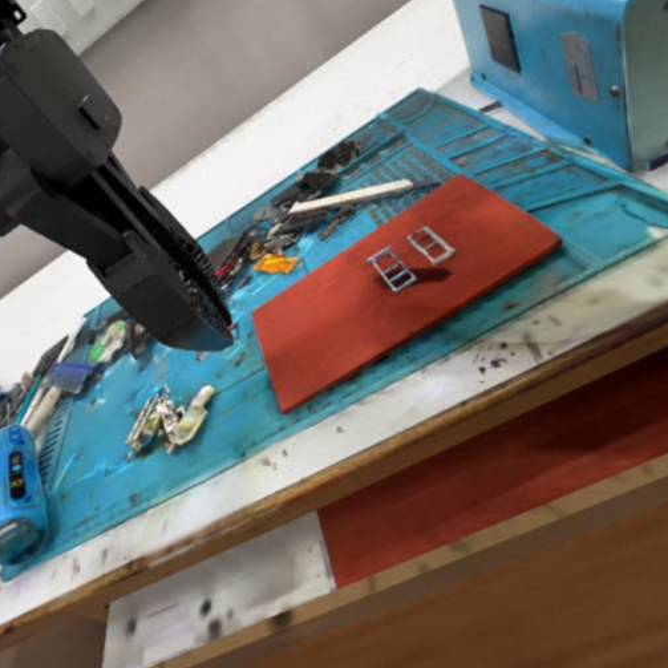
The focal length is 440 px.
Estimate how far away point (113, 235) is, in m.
0.193
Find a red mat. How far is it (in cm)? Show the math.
Pixel: (352, 302)
Edge pixels: (267, 365), (516, 205)
Size in the image = √((516 − 267)² + (365 − 205)²) = 296 px
Actual size ≈ 17.5 cm
Depth = focal length × actual size / size in the image = 440 × 17.5 / 296 = 26.0 cm
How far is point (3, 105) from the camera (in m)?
0.149
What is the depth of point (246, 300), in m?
0.358
